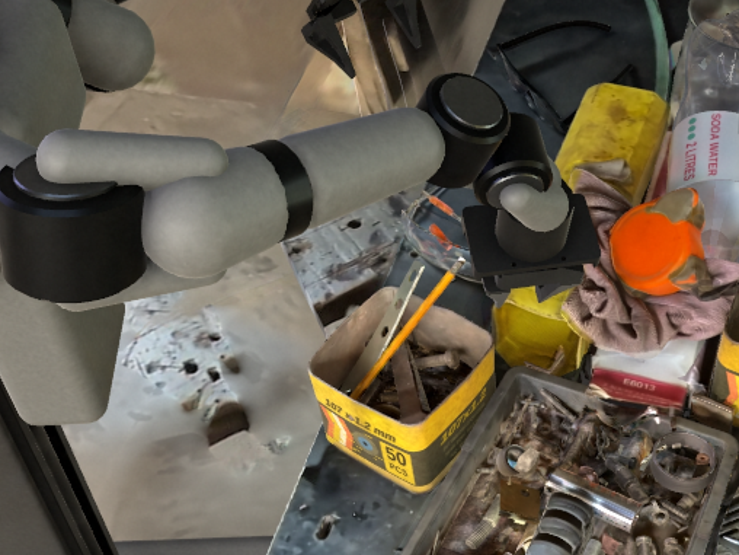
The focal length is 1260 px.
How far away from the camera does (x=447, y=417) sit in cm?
112.9

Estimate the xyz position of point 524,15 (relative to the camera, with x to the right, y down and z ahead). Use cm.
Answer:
(20.3, -34.3, 166.2)

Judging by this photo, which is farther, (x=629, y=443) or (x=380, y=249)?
(x=380, y=249)

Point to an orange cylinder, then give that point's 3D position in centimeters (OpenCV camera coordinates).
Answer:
[669,255], at (27.8, -2.0, 117.6)

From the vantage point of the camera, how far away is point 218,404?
243.0cm

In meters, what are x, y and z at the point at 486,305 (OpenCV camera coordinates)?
(0.123, 0.029, 1.324)

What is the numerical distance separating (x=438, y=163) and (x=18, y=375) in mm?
547

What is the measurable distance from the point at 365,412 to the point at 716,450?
0.320 m

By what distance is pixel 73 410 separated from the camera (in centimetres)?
124.4

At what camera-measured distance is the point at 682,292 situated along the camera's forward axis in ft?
3.917

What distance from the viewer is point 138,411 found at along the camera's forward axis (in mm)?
2436

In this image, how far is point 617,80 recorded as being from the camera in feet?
5.008

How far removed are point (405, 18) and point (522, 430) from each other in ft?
1.880

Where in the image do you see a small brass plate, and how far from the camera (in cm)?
(512,496), 113.2 cm

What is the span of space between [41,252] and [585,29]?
1.072 metres

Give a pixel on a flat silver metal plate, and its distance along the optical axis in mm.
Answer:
(376, 344), 1202 mm

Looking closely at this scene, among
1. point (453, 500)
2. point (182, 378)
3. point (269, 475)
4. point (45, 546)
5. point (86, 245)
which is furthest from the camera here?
point (182, 378)

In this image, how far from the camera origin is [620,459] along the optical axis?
1152mm

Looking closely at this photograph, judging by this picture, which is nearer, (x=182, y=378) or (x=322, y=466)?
(x=322, y=466)

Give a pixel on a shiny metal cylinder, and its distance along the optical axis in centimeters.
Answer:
[565,482], 111.7 centimeters

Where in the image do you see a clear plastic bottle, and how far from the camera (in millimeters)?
(735, 111), 1251 millimeters

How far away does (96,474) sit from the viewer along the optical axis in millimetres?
2346
